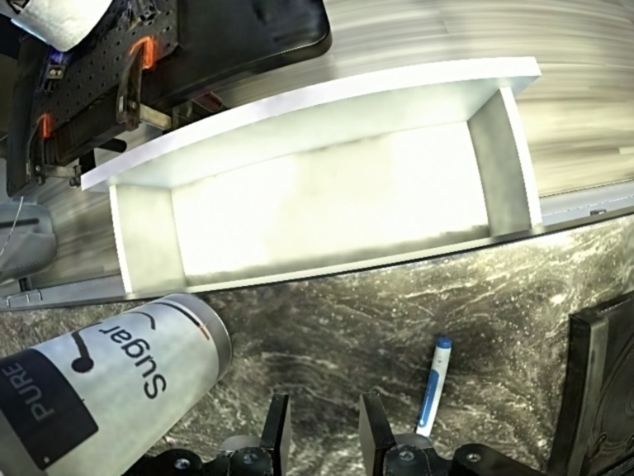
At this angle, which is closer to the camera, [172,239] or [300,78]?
[172,239]

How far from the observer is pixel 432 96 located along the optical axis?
0.240 meters

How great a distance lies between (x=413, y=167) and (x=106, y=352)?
35.3 cm

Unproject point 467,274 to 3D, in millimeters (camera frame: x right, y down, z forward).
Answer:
(95, 23, 177)

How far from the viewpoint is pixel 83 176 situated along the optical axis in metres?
0.282

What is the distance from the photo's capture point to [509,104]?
0.735 feet

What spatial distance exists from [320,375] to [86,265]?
5.326 feet

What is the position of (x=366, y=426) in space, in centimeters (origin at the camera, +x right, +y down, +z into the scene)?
(1.7, 6.7, 9.4)

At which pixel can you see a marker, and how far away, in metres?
(424, 426), 0.175 metres

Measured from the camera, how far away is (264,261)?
396 millimetres

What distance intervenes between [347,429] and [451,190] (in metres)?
0.288

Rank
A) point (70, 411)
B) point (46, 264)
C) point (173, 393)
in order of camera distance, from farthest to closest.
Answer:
point (46, 264) → point (173, 393) → point (70, 411)

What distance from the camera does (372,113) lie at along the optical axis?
27.2 centimetres

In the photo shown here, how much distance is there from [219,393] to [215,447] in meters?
0.066

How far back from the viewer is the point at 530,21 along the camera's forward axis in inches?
32.24

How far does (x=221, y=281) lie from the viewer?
0.410 metres

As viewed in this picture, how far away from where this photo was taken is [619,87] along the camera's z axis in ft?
2.457

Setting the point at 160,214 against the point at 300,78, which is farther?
the point at 300,78
